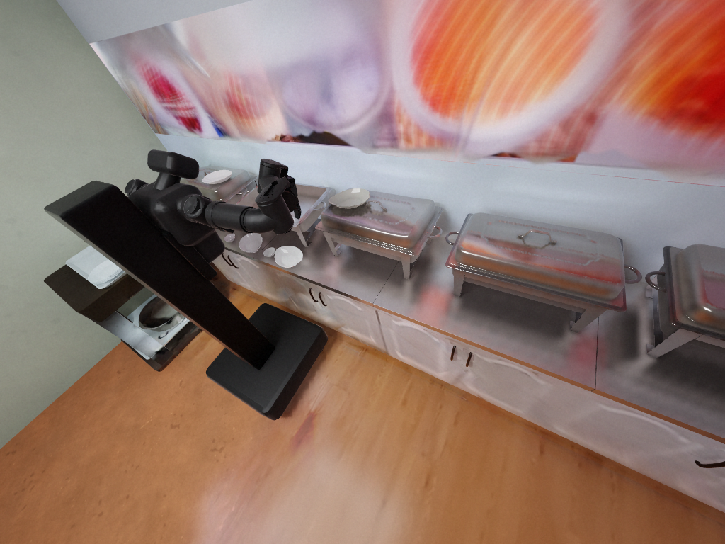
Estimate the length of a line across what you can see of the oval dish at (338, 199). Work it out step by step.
Physical size ≈ 19.3 cm
Opposite edges: (329, 198), (368, 198)
Size in pixels = 368 - 329 = 39 px
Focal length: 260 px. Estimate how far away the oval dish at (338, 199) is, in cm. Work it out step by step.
Distance = focal length * physical size / size in pixels = 260 * 19.3 / 39 = 128.7 cm
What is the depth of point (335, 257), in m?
1.40
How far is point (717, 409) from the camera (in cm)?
73.7
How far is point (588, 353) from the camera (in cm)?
88.7
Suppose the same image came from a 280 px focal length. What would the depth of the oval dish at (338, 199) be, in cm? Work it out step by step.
Distance = focal length * physical size / size in pixels = 280 * 19.3 / 39 = 138.6 cm
